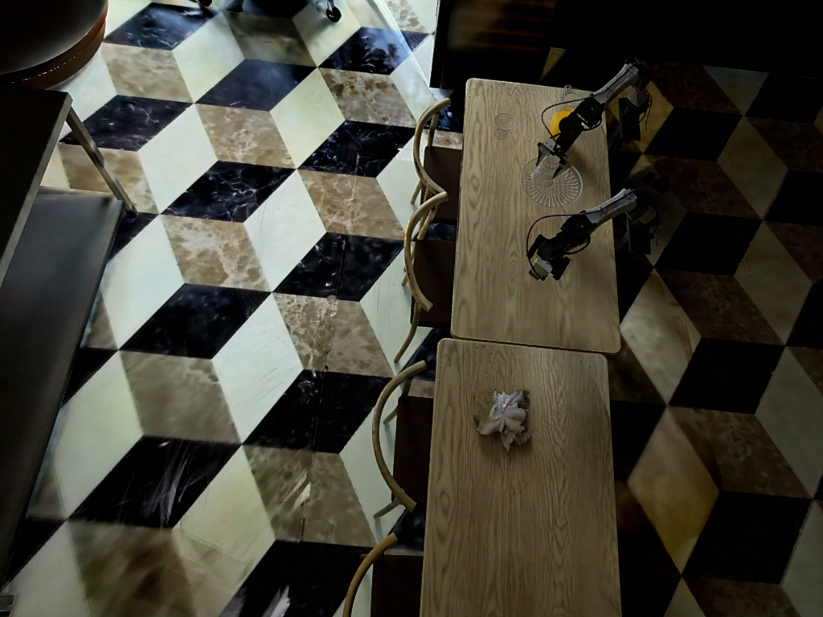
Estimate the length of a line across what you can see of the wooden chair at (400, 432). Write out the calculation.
Real size ≈ 47.0 cm
Opposite edges: (396, 506), (405, 368)
Apparent size = sqrt((405 - 396)^2 + (506 - 368)^2) = 138 px
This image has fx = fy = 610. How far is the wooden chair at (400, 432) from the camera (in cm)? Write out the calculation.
Depth = focal length * real size / apparent size = 610 * 47.0 / 138 = 207.8 cm
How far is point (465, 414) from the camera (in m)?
2.007
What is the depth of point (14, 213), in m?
2.109
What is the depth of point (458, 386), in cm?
204.4
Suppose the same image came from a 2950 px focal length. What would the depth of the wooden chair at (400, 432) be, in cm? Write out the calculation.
Depth = focal length * real size / apparent size = 2950 * 47.0 / 138 = 1004.7 cm
